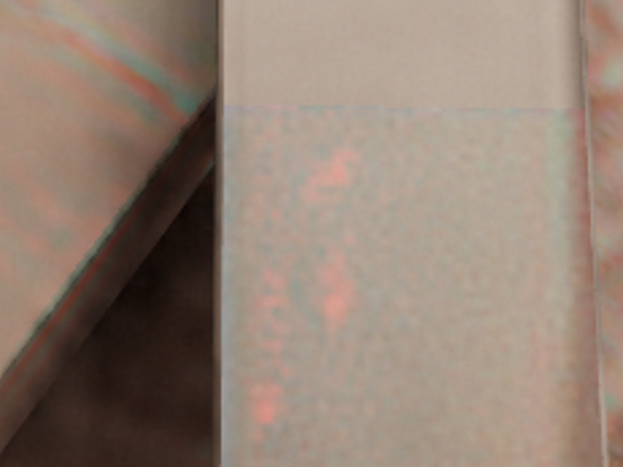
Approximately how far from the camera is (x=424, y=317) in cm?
11.5

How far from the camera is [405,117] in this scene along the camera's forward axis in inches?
4.71

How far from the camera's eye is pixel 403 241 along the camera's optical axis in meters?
0.117

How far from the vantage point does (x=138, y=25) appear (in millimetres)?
138

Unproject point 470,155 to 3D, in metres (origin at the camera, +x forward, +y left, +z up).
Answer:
(0.119, -0.012, 0.006)

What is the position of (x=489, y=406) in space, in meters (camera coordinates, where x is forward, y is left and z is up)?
(0.114, -0.013, -0.012)

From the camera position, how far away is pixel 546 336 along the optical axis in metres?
0.116

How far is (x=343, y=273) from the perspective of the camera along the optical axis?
11.6 centimetres

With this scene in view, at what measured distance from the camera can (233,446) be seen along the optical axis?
0.112 metres

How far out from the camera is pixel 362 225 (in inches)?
4.61

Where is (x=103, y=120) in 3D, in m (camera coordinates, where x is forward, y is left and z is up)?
(0.135, 0.018, 0.010)

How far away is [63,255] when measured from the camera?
0.131 metres
